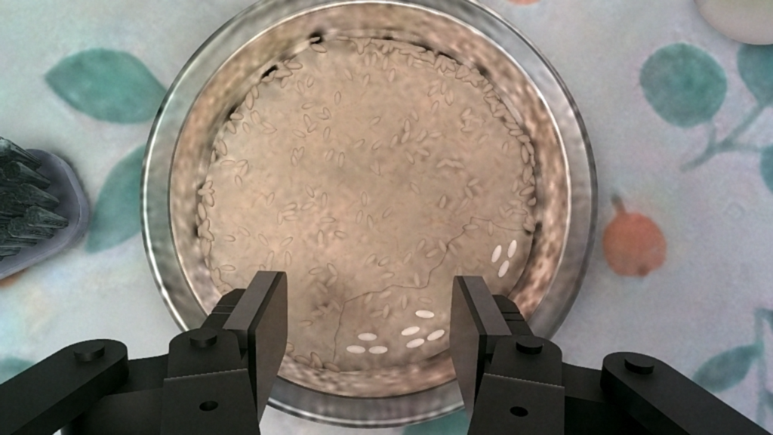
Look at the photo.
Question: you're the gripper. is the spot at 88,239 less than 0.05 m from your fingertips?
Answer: no

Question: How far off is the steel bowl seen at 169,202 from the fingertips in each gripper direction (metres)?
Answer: left by 0.058, up by 0.022, forward by 0.031

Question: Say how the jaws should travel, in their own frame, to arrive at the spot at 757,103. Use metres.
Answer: right by 0.142, up by 0.047, forward by 0.083

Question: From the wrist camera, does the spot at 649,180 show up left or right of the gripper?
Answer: right

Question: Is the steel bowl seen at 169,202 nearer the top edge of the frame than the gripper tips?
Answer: yes

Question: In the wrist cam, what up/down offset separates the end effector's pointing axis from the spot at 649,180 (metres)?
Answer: up by 0.020

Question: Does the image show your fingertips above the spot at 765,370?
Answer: yes

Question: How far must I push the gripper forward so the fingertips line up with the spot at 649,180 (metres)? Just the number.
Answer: 0.073

